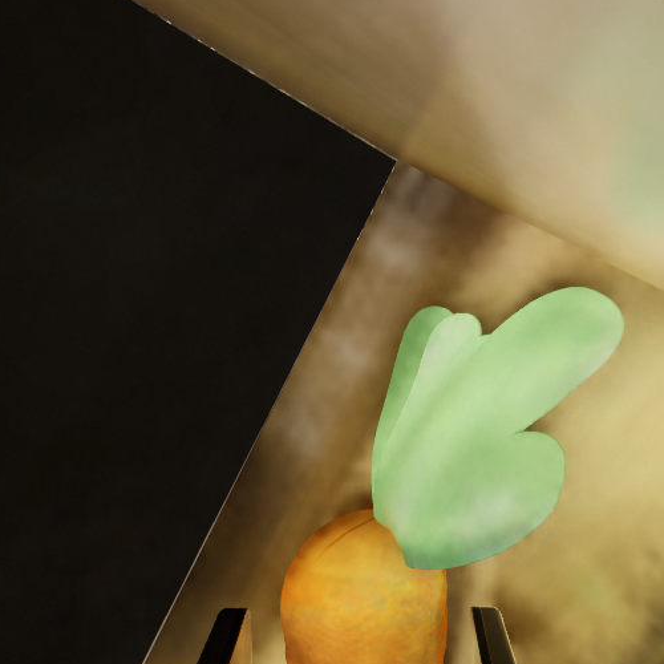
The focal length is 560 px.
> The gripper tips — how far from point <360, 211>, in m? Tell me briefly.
0.119 metres.
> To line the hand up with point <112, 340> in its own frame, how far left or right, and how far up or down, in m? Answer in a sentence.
Shift 0.064 metres to the left and 0.067 metres up.
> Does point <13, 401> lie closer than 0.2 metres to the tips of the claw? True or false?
true
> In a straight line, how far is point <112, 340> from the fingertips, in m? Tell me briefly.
Estimated at 0.095 metres.
